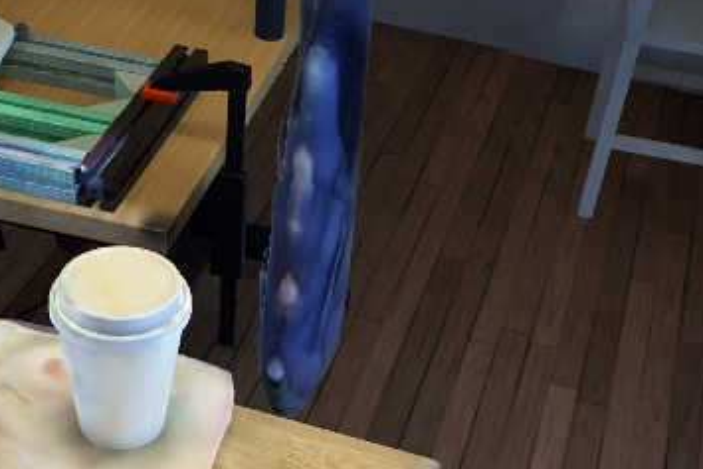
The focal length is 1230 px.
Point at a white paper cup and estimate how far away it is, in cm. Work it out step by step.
Position in the image: (117, 384)
Opposite edges: (71, 391), (170, 389)
Size in the image = √((170 − 71)² + (391 − 389)²) = 99 px
Real size ≈ 6.4 cm
Distance from the camera = focal length × real size ÷ size in the image = 1230 × 6.4 ÷ 99 = 79.5 cm
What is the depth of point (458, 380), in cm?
232.2
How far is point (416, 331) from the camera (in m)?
2.427
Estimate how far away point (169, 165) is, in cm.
119.8
